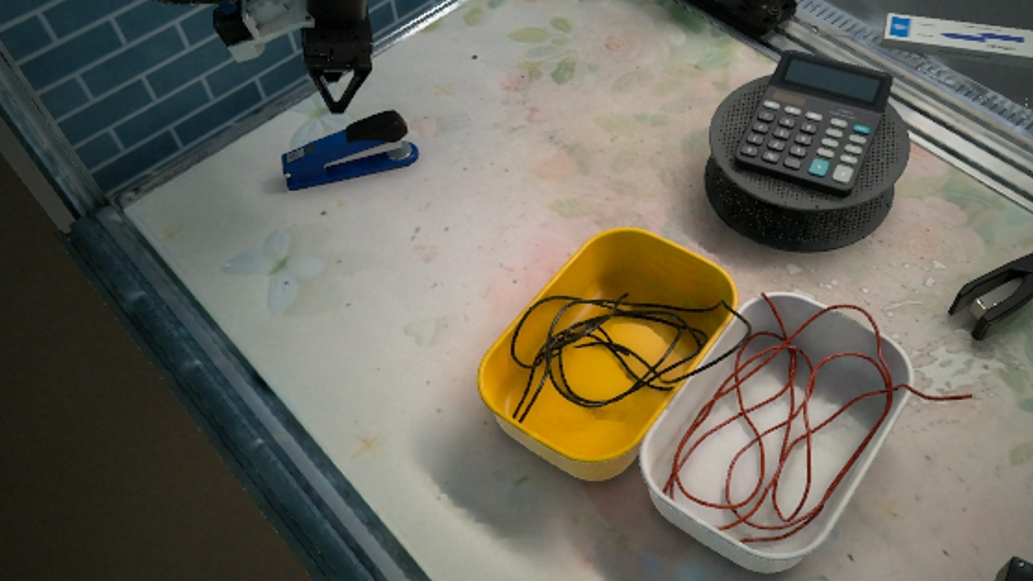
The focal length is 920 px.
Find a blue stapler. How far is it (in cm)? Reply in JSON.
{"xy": [352, 158], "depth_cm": 104.5}
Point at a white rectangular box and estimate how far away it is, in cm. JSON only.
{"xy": [958, 45], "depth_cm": 107.7}
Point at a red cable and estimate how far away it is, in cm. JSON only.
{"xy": [787, 524], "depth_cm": 77.1}
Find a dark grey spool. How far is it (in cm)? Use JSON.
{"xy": [809, 215], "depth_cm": 96.8}
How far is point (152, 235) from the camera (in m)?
1.035
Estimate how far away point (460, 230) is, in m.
1.002
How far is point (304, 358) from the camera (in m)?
0.924
